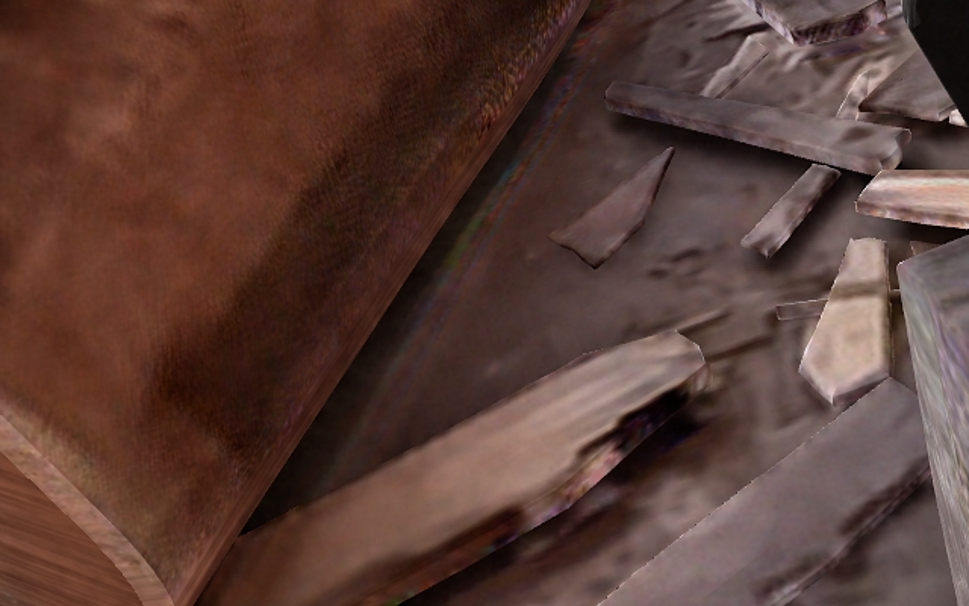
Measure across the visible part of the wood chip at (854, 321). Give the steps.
True size ~ 1.7 cm
Endpoints: (823, 309), (893, 337)
Size in pixels = sqrt((893 - 823)**2 + (337 - 309)**2) = 75 px
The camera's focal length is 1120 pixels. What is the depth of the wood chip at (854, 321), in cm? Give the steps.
Distance from the camera = focal length * true size / size in pixels = 1120 * 1.7 / 75 = 25.4 cm
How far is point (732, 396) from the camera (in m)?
0.255
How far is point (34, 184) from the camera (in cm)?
20.1
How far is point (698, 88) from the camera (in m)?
0.350
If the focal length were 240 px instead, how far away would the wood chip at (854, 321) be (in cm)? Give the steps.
Distance from the camera = focal length * true size / size in pixels = 240 * 1.7 / 75 = 5.4 cm
